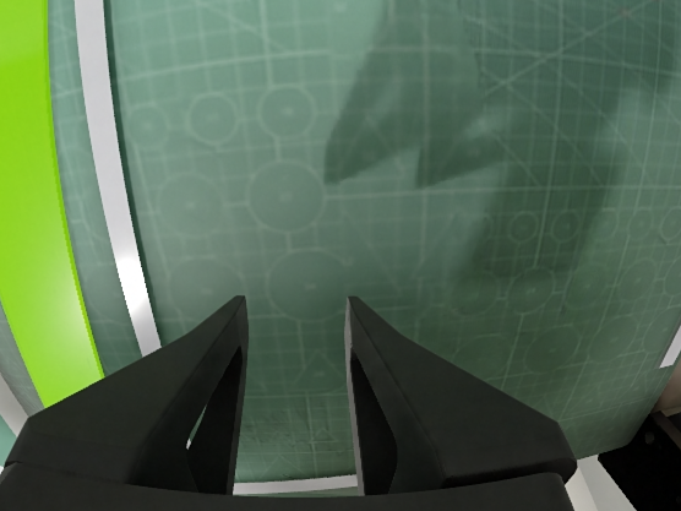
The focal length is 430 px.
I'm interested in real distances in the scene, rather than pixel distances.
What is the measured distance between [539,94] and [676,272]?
5.22 inches

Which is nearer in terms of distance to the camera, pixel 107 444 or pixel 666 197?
pixel 107 444

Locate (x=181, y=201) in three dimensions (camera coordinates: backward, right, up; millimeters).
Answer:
(-144, -57, 19)

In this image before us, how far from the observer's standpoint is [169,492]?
0.123 ft

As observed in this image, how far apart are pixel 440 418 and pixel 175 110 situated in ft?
0.403

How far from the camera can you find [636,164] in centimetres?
14.6

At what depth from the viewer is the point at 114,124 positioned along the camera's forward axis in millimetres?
125

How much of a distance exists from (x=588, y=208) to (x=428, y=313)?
81 millimetres

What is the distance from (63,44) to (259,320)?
0.132 metres

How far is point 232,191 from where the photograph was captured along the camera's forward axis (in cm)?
14.4

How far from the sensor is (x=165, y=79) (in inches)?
4.81

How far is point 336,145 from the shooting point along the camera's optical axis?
5.43 inches

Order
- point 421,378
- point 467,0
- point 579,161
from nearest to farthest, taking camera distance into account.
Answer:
point 421,378 < point 467,0 < point 579,161

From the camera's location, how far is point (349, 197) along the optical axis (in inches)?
5.82

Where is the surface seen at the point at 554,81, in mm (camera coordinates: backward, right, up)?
(-129, 77, 61)

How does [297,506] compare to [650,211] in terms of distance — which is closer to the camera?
[297,506]

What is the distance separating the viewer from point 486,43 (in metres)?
0.123

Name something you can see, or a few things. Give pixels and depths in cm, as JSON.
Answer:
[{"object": "lime-green strip", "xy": [32, 233], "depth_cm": 14.1}, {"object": "white offcut strip", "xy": [146, 340], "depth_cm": 17.2}]
